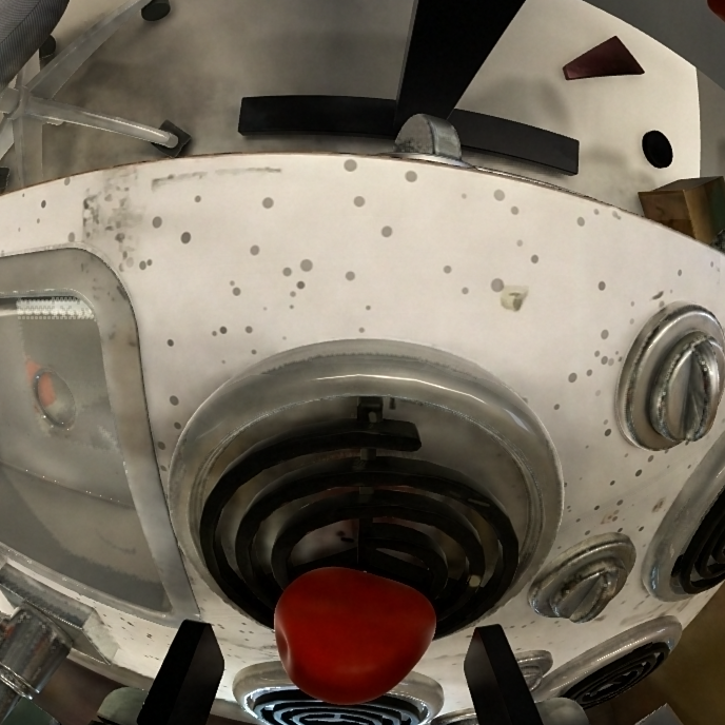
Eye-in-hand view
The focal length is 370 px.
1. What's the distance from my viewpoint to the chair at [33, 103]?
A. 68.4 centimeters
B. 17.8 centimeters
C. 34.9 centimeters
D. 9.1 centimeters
C.
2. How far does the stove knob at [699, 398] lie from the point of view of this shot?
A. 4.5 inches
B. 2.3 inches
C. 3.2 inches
C.
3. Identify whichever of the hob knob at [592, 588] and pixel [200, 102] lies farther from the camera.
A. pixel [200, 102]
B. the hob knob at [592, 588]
A.
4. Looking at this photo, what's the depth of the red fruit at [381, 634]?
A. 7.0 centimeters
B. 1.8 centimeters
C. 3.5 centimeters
A.
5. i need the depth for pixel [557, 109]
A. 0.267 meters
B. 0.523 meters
B.
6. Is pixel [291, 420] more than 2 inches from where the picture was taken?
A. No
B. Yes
B.
